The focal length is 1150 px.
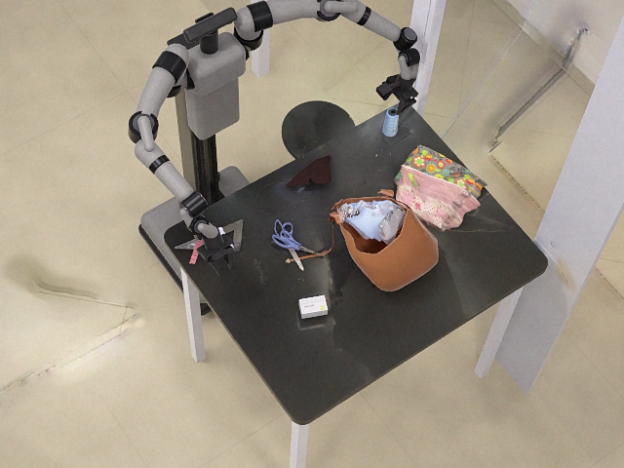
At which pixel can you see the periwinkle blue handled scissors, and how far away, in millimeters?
(292, 244), 3729 millimeters

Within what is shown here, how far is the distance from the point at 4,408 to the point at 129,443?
0.506m

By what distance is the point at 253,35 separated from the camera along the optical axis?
11.925ft

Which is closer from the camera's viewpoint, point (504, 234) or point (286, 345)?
point (286, 345)

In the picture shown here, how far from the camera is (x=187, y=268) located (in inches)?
145.46

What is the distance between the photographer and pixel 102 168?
4985 millimetres

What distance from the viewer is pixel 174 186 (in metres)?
3.348

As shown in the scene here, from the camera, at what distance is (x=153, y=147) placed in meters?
3.356

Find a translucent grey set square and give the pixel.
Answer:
(235, 226)

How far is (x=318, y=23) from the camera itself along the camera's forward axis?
544.5cm

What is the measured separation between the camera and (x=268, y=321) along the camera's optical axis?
11.841 feet

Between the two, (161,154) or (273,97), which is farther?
(273,97)

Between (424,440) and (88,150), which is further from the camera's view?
(88,150)

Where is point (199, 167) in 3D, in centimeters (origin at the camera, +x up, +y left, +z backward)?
(24.9, 41.9, -427.6)

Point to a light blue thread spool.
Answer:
[390,116]

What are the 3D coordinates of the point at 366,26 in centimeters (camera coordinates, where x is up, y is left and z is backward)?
(66.7, -17.4, -369.7)

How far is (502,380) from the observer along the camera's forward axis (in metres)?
4.541

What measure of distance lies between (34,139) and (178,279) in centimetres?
101.2

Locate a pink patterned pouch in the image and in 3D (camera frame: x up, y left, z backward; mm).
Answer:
(436, 206), at (91, -408, -3767)

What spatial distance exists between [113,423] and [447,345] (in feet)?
4.421

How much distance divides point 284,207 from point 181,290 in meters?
0.942
